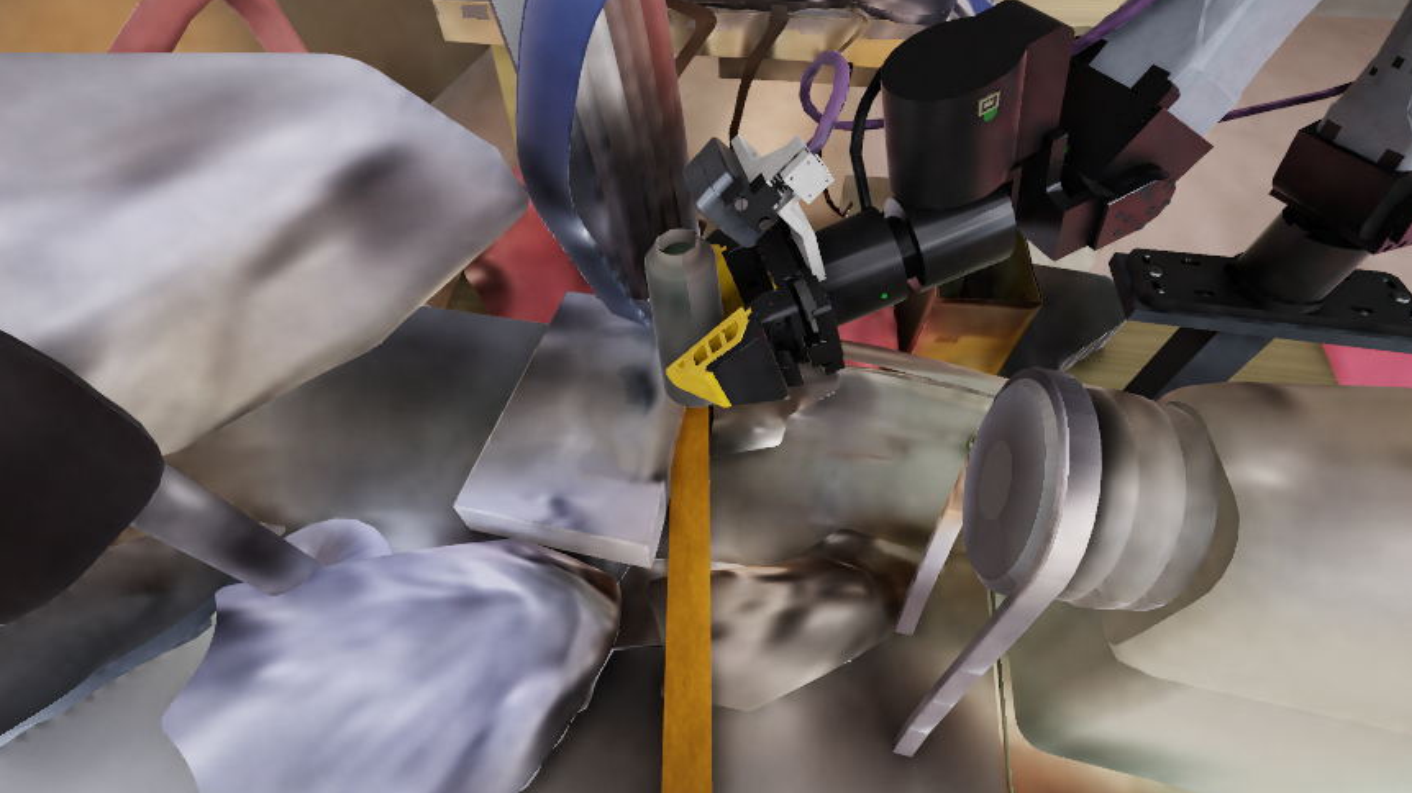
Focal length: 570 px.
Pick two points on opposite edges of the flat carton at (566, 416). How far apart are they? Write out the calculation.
Actual span ≈ 12.8 cm
Endpoints: (506, 403), (676, 441)
Apparent span = sqrt((676 - 506)^2 + (441 - 403)^2) = 174 px
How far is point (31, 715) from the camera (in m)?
0.319
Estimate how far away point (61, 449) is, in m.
0.187
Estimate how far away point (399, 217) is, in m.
0.322
